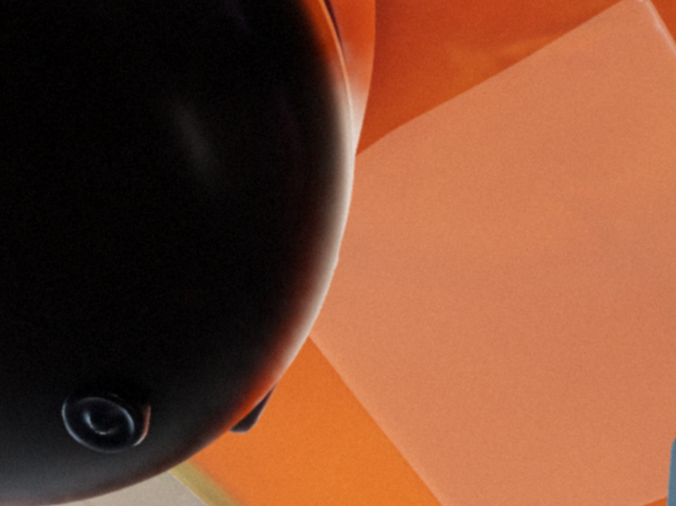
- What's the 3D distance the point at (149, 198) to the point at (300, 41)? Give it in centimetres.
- It's about 6.5 cm.
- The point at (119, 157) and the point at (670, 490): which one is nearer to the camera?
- The point at (670, 490) sits closer.
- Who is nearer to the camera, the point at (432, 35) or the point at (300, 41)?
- Going with the point at (300, 41).
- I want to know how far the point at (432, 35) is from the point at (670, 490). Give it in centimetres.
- Estimated: 41.4 cm.
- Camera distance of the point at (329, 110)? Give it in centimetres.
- It's 32.4 cm away.
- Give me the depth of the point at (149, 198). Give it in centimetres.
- Depth: 29.0 cm.
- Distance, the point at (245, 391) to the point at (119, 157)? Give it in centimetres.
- approx 10.0 cm
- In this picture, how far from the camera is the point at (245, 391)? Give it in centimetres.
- Roughly 34.9 cm.
